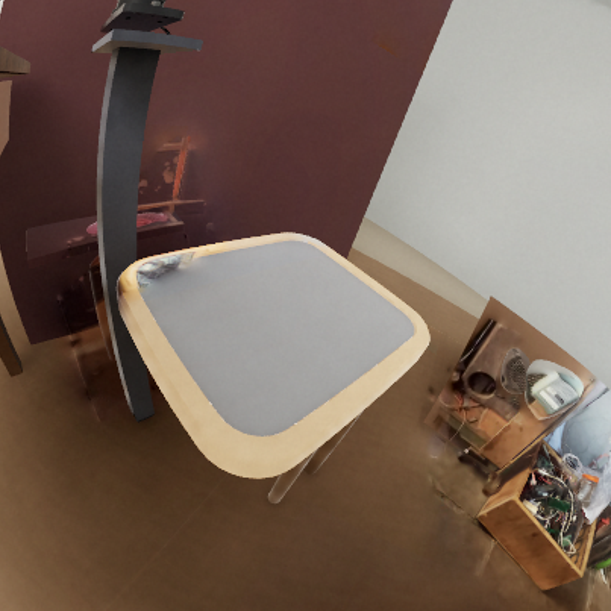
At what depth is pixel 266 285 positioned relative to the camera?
42.3 centimetres

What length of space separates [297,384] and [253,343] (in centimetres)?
6.7

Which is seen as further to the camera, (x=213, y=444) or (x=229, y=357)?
(x=229, y=357)

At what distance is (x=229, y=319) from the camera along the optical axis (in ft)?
1.153

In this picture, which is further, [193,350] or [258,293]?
[258,293]

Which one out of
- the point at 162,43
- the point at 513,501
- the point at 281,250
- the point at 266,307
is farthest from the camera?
the point at 513,501

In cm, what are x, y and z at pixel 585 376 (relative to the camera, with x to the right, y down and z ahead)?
(81.5, 21.0, 62.1)

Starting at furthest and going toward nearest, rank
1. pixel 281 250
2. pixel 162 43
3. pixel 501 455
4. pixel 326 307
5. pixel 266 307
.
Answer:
pixel 501 455, pixel 281 250, pixel 326 307, pixel 266 307, pixel 162 43

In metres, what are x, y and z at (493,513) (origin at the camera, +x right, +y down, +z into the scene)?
(0.522, 0.594, 0.622)

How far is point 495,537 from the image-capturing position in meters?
0.612

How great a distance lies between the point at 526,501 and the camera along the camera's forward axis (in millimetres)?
623

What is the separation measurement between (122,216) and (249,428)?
0.351m

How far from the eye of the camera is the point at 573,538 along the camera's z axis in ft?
1.702

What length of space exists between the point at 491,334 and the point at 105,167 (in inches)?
40.71

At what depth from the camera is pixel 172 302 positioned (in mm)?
344

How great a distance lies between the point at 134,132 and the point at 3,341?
71.6 centimetres

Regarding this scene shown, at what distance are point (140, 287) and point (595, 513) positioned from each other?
1.333 meters

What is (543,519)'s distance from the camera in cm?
57.3

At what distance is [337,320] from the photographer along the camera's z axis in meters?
0.406

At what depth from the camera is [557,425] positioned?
64.2 cm

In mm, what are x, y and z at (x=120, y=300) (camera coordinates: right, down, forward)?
(-219, -6, 322)

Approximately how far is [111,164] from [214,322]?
0.260 meters

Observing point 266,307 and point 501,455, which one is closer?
point 266,307
